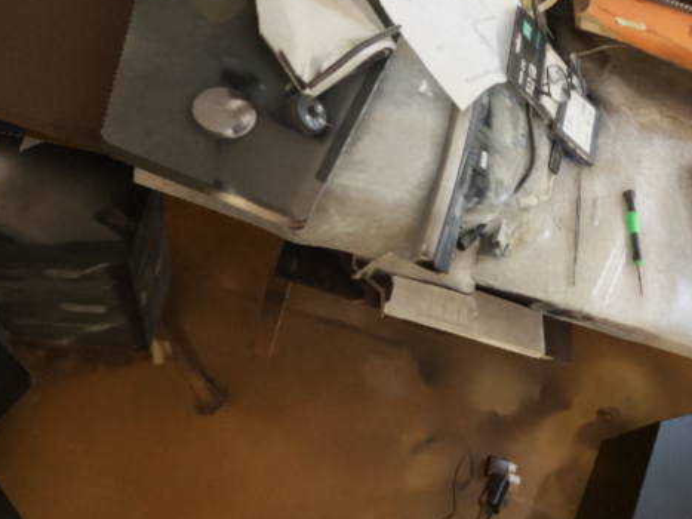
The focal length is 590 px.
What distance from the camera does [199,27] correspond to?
56.4 cm

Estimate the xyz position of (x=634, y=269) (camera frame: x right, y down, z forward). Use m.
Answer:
(0.316, 0.010, 0.633)

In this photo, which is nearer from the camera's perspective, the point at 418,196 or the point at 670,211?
the point at 418,196

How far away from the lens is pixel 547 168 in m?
0.66

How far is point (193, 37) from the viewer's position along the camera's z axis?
55.7 cm

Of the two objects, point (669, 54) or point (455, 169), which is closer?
point (455, 169)

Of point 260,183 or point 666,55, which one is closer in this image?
point 260,183

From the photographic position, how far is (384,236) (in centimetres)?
57.5

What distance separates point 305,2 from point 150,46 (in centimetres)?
16.4

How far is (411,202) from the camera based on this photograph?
0.57 m

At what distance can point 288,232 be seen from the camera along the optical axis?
575 mm

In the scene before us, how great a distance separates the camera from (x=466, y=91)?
0.60 meters

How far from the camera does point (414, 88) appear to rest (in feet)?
2.06

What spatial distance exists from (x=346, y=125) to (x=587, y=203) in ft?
0.99

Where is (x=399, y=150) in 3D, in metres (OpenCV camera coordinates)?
(0.054, -0.109, 0.582)

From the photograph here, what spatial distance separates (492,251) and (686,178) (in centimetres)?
31.5

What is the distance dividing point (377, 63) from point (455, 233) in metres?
0.20
